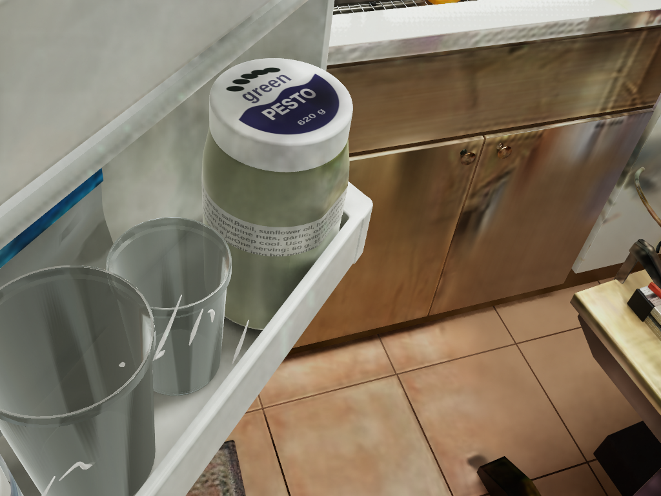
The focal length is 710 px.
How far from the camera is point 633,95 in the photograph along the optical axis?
149.1 cm

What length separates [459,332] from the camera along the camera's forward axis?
6.299ft

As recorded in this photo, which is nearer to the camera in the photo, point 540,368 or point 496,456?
point 496,456

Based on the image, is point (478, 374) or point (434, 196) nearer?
point (434, 196)

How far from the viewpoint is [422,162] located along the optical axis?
141.3cm

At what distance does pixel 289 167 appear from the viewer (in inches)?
14.16

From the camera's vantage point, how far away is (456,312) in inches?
76.75

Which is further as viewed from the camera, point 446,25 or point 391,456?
point 391,456

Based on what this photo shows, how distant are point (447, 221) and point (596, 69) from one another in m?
0.432

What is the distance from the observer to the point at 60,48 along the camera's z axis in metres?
0.148

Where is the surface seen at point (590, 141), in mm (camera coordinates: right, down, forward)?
(563, -230, 1547)

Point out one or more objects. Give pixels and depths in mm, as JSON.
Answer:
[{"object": "cupboard door", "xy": [505, 234], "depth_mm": 1703}]

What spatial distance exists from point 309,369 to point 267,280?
1409 mm

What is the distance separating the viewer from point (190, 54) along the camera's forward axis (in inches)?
7.63

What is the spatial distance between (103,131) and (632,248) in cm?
102.1

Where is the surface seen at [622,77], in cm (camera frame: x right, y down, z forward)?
(58.9, -34.3, 143.9)

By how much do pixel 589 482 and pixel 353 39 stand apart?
1167mm

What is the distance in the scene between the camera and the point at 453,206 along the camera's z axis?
155.4 centimetres
